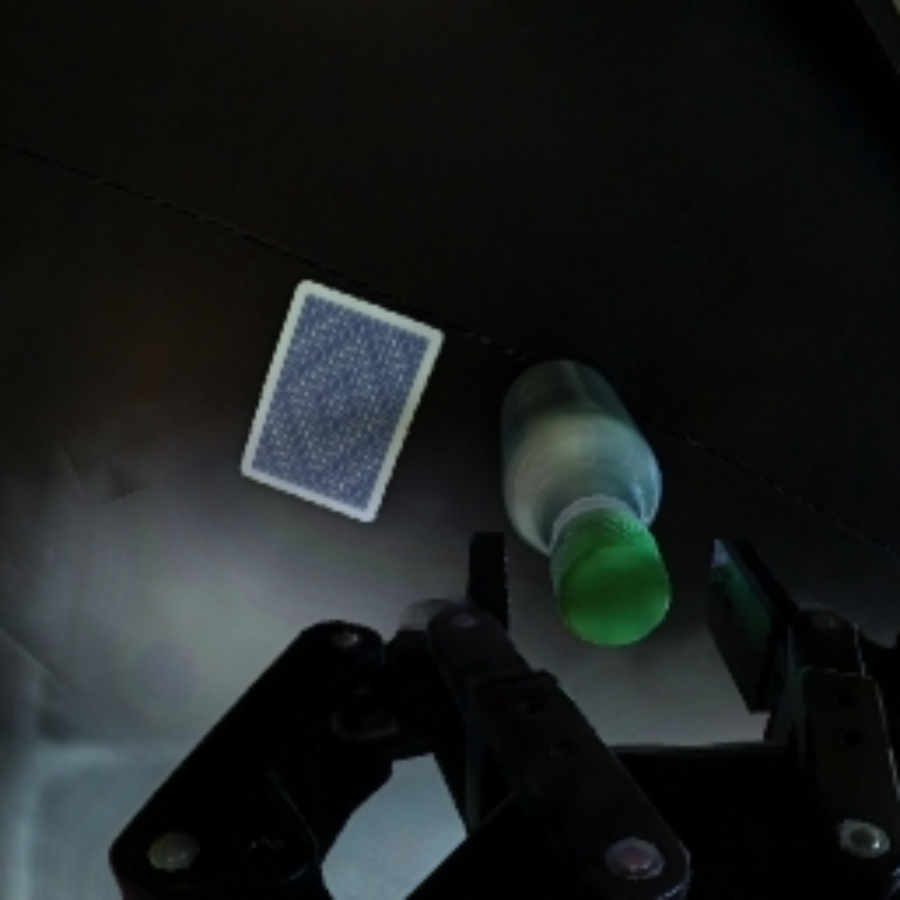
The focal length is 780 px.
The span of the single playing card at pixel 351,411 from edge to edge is 0.063 m.
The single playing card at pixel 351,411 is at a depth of 0.312 m.
